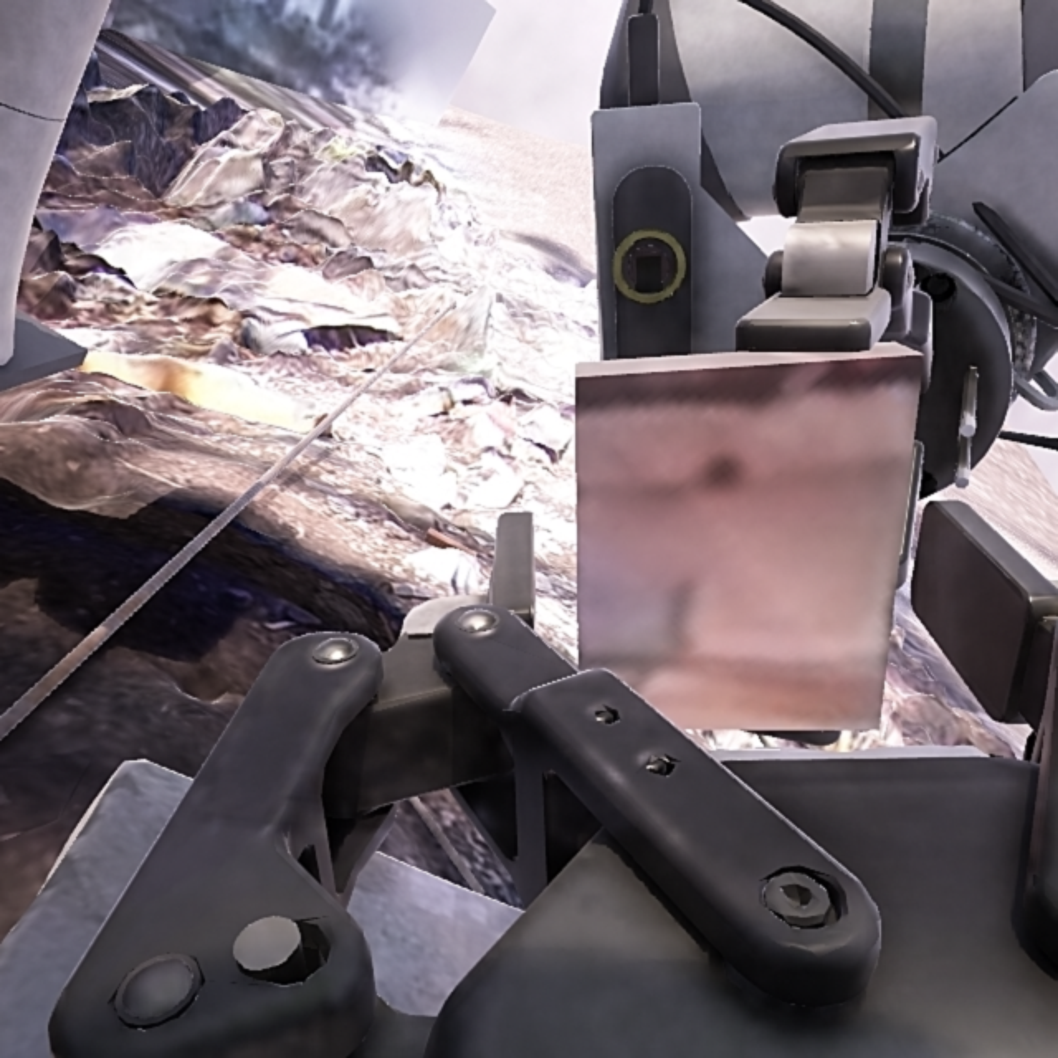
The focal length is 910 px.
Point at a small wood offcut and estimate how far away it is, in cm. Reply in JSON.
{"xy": [812, 450], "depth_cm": 14.4}
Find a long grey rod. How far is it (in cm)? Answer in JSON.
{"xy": [25, 706], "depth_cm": 44.8}
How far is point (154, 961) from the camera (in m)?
0.072
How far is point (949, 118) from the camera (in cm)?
32.0
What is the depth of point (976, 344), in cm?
24.3
